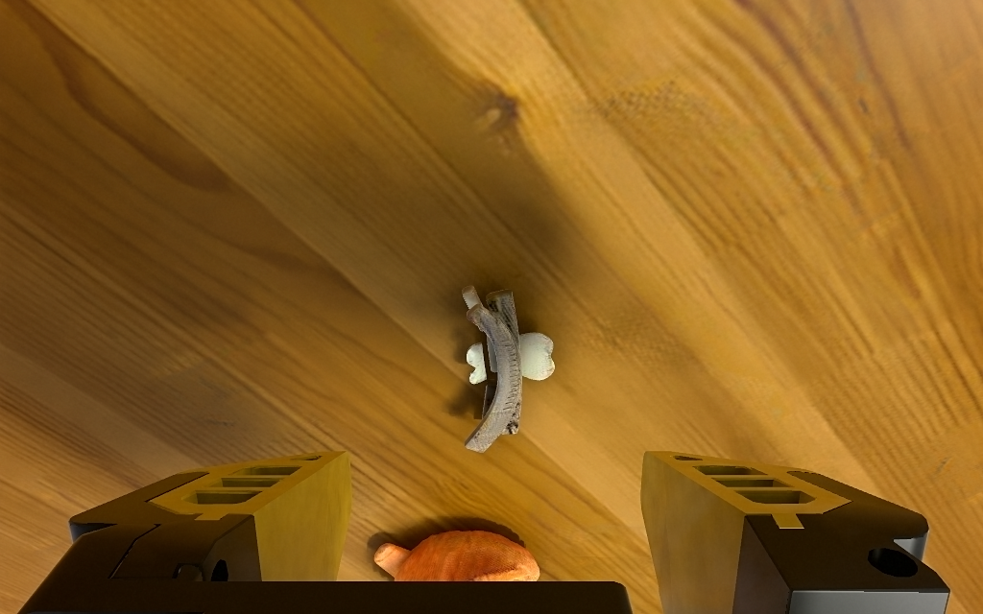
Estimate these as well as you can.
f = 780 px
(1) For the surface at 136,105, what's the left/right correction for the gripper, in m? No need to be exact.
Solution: 0.08 m to the left
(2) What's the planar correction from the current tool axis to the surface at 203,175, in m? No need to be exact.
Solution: 0.07 m to the left, 0.06 m up
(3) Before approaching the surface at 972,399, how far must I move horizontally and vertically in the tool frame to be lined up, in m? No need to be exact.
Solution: 0.14 m to the right, 0.01 m down
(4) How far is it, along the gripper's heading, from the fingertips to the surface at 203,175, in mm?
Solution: 33 mm
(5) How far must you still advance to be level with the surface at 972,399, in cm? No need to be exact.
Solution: 6 cm
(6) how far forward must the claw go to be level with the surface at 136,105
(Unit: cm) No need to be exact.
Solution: 3 cm
